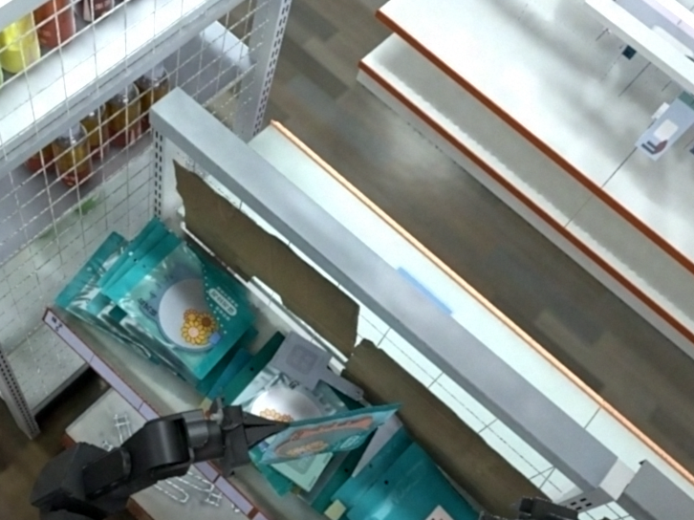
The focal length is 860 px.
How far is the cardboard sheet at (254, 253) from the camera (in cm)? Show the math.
Actual span ≈ 42.7 cm
Edge pixels: (179, 195), (357, 334)
Span in the image = √((357 - 179)² + (334 - 195)²) = 226 px
Depth = focal length × actual span / span in the image = 860 × 42.7 / 226 = 162.5 cm
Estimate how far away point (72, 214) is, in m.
2.02
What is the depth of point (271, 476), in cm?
148.9
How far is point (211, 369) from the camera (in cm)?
158.3
